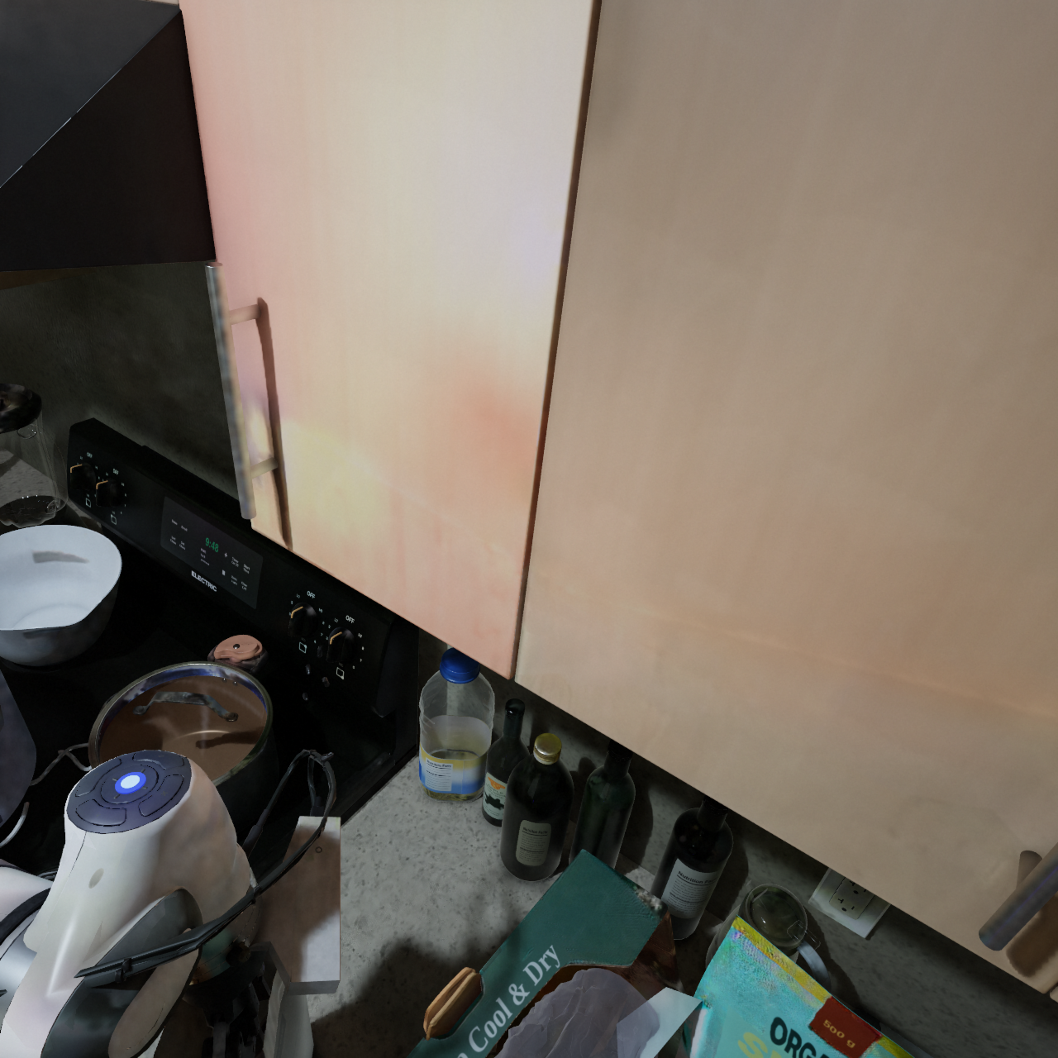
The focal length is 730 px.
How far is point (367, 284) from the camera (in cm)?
46.4
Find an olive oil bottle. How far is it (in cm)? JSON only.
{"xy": [527, 853], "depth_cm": 98.6}
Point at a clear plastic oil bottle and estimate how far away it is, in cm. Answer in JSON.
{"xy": [444, 704], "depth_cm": 100.4}
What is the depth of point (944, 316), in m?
0.295
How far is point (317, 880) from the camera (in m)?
0.584
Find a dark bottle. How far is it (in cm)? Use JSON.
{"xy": [685, 896], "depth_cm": 92.3}
